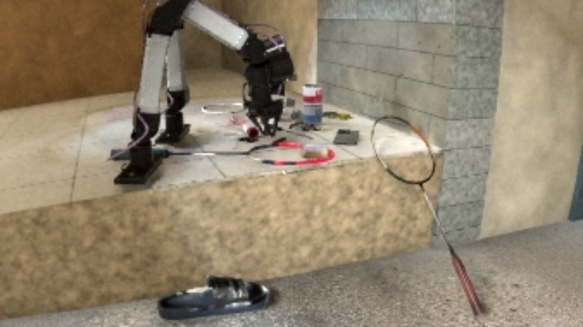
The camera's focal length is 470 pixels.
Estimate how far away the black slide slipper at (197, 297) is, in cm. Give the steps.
Physical span ≈ 30.1 cm
Edges: (157, 302), (268, 289)
Span in pixels = √((268 − 157)² + (302 − 289)²) = 112 px
Depth = focal length × physical span / span in pixels = 470 × 30.1 / 112 = 126.3 cm
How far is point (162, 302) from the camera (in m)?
1.16
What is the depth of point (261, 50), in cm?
115.3
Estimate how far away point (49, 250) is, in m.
1.03
